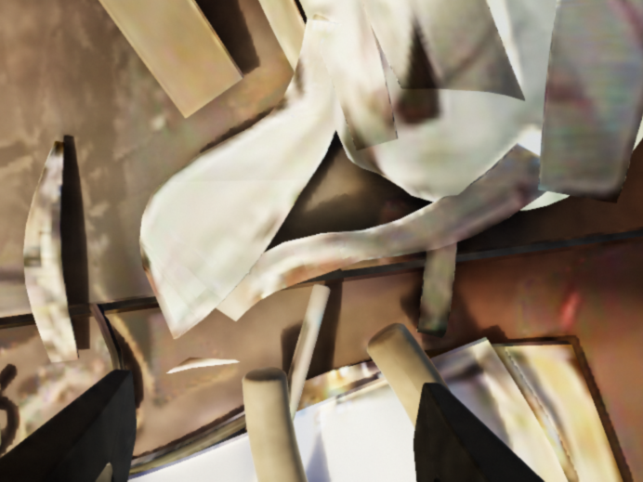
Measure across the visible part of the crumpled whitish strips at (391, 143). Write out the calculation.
True size ≈ 10.0 cm
Endpoints: (220, 143), (639, 143)
Size in pixels = 639 - 220 = 419 px
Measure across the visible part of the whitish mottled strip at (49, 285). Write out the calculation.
True size ≈ 5.7 cm
Endpoints: (42, 171), (54, 362)
Size in pixels = √((54 - 42)² + (362 - 171)²) = 191 px
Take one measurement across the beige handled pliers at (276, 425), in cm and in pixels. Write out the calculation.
True size ≈ 1.2 cm
Endpoints: (247, 432), (293, 422)
Size in pixels = √((293 - 247)² + (432 - 422)²) = 47 px
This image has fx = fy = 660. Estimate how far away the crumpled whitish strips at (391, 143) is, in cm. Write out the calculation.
Depth = focal length × true size / size in pixels = 660 × 10.0 / 419 = 15.8 cm
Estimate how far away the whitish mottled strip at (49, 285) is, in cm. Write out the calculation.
Depth = focal length × true size / size in pixels = 660 × 5.7 / 191 = 19.7 cm
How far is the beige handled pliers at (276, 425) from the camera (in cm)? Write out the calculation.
Depth = focal length × true size / size in pixels = 660 × 1.2 / 47 = 16.9 cm
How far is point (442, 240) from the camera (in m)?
0.173
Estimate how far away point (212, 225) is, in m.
0.172
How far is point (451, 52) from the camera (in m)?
0.154
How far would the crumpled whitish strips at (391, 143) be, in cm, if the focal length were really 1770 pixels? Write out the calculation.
Depth = focal length × true size / size in pixels = 1770 × 10.0 / 419 = 42.2 cm
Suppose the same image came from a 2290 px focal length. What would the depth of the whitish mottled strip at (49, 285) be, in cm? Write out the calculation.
Depth = focal length × true size / size in pixels = 2290 × 5.7 / 191 = 68.3 cm
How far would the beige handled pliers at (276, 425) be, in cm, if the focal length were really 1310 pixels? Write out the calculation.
Depth = focal length × true size / size in pixels = 1310 × 1.2 / 47 = 33.4 cm
